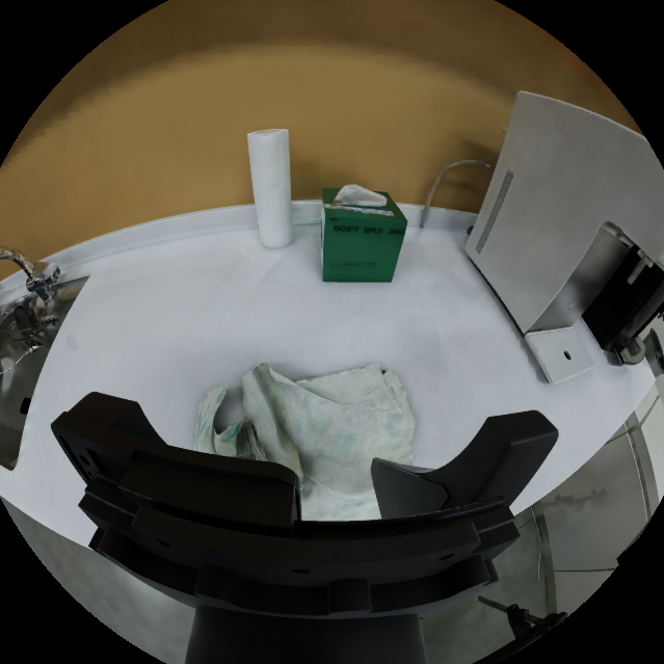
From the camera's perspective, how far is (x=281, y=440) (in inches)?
9.25

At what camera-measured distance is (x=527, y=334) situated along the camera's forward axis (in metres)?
0.34

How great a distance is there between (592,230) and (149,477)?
42.3cm

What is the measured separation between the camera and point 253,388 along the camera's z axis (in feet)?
0.85

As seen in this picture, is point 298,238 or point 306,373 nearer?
point 306,373

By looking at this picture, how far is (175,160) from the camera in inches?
14.27

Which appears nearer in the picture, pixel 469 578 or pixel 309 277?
pixel 469 578

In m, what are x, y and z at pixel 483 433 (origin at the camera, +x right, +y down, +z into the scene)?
(0.036, 0.024, 0.050)

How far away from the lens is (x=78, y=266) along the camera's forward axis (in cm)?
42.1

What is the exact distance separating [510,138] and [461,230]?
318 mm

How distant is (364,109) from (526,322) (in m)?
0.48

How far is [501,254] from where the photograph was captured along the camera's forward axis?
37.5 centimetres

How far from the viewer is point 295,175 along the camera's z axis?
17.77 inches

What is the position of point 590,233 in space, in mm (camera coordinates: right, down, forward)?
(333, -127, 188)

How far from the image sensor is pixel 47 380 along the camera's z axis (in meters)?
0.23

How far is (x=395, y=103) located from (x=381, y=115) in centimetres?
4.0

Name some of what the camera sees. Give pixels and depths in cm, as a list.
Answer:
- faucet (46,288): 34.4 cm
- white tissue (353,192): 32.2 cm
- silver water dispenser (559,192): 21.9 cm
- white paper towel roll (274,219): 40.3 cm
- green tissue box (359,257): 36.8 cm
